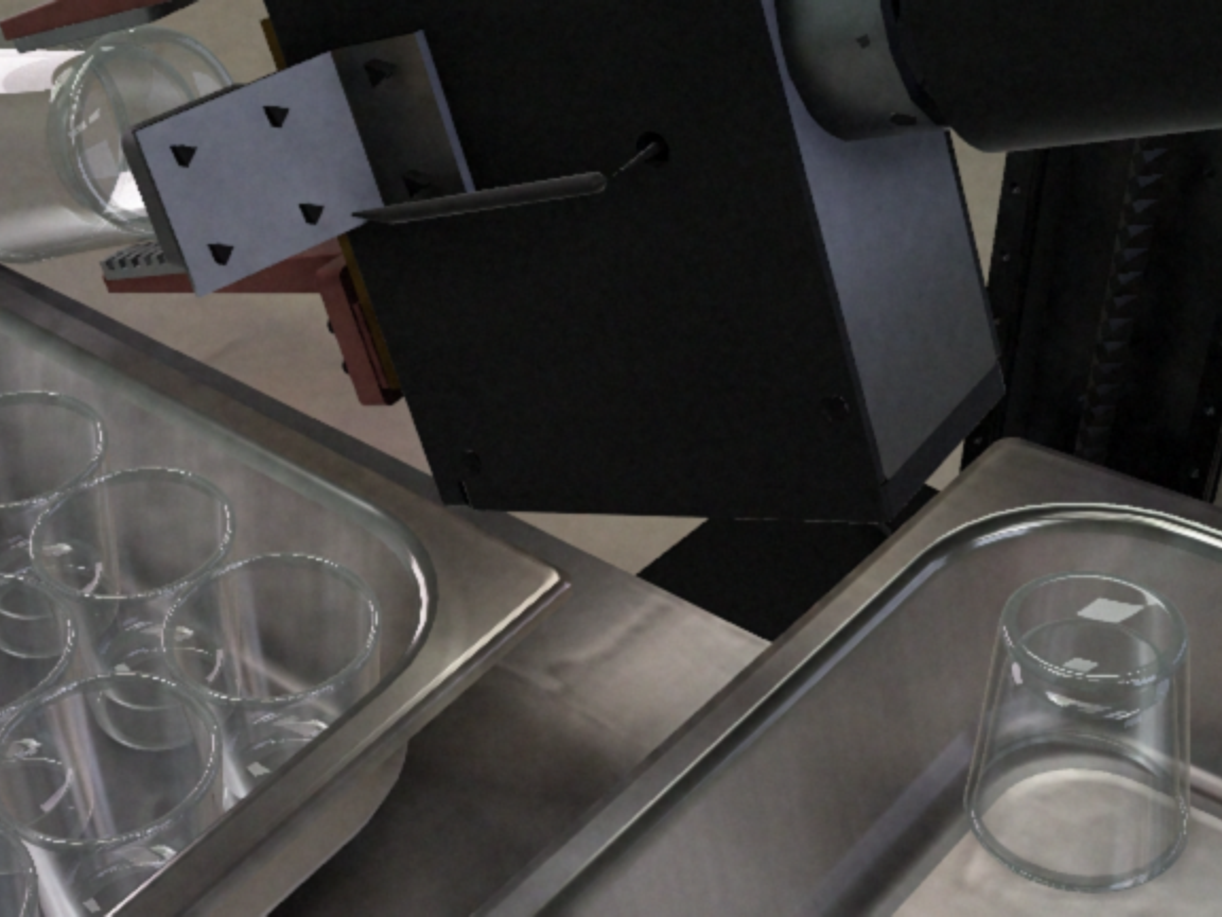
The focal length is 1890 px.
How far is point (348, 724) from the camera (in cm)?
41.2
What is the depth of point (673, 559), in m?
1.29
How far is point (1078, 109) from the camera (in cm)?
23.0
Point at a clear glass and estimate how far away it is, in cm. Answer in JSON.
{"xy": [1121, 716], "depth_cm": 41.1}
